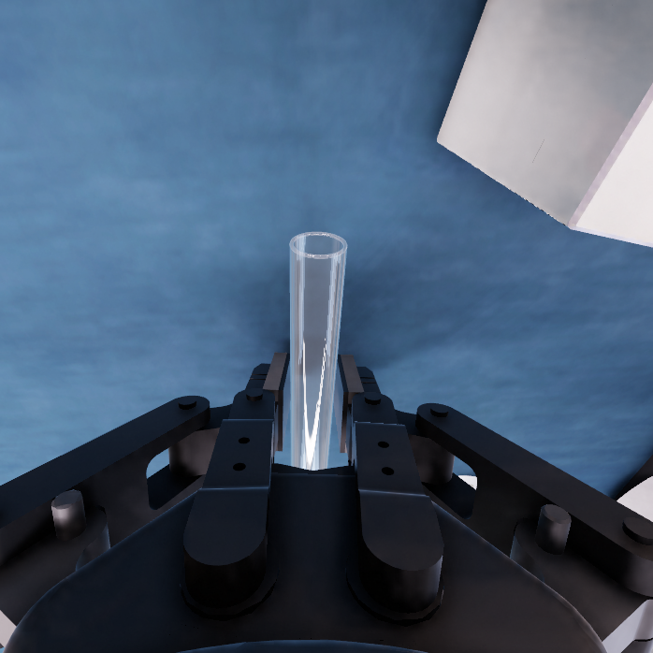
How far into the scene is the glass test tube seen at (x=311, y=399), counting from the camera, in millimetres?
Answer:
152 mm
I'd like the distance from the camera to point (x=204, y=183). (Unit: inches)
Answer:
4.8 in
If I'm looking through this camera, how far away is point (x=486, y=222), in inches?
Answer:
5.4 in
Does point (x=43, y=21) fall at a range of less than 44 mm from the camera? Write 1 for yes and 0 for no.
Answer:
0
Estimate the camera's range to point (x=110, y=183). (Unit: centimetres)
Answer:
11.8 cm
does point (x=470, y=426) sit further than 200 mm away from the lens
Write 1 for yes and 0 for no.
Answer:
0
